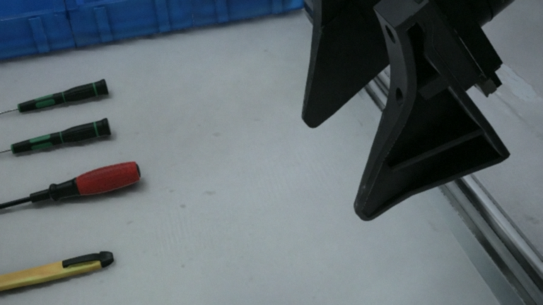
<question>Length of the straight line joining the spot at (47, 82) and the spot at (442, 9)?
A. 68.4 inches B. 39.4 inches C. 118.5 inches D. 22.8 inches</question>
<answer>D. 22.8 inches</answer>
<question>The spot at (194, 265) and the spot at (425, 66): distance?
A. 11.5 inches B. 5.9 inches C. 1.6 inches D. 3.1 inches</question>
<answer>A. 11.5 inches</answer>
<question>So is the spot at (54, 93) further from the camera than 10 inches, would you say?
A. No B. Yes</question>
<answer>B. Yes</answer>
